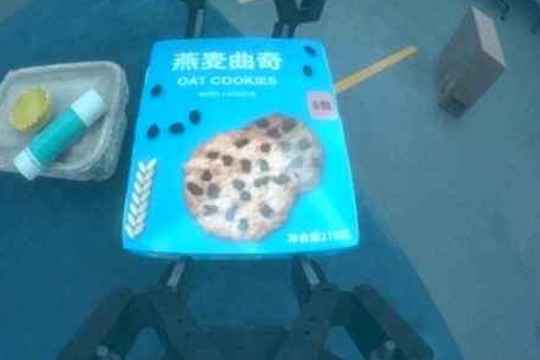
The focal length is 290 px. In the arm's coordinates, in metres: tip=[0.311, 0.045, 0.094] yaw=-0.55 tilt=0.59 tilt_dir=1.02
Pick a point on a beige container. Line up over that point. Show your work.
Beige container: pixel (113, 146)
Where the gripper would land: (240, 273)
Gap right in the image: about -0.113 m
Gap up in the image: about 0.102 m
Image right, in the arm's axes = (cos(yaw), sin(yaw)) = (cos(-0.55), sin(-0.55)) = (0.853, -0.523)
Image up, in the arm's axes = (-sin(yaw), cos(yaw)) = (0.523, 0.853)
Move = gap right * image right + gap up * image up = -0.113 * (0.853, -0.523) + 0.102 * (0.523, 0.853) = (-0.043, 0.146) m
Goal = tip + move = (0.311, 0.045) + (-0.043, 0.146) = (0.268, 0.191) m
Length of the move = sqrt((-0.043)^2 + 0.146^2) = 0.152 m
Lined up before moving (within 0.02 m)? 0.152 >= 0.02, so no
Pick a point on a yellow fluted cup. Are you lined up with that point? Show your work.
Yellow fluted cup: pixel (37, 100)
Where the gripper would land: (240, 273)
Gap right in the image: about -0.190 m
Gap up in the image: about 0.132 m
Image right, in the arm's axes = (cos(yaw), sin(yaw)) = (cos(-0.55), sin(-0.55)) = (0.853, -0.523)
Image up, in the arm's axes = (-sin(yaw), cos(yaw)) = (0.523, 0.853)
Move = gap right * image right + gap up * image up = -0.190 * (0.853, -0.523) + 0.132 * (0.523, 0.853) = (-0.093, 0.212) m
Goal = tip + move = (0.311, 0.045) + (-0.093, 0.212) = (0.218, 0.257) m
Length of the move = sqrt((-0.093)^2 + 0.212^2) = 0.232 m
Lined up (within 0.02 m)? 0.232 >= 0.02, so no
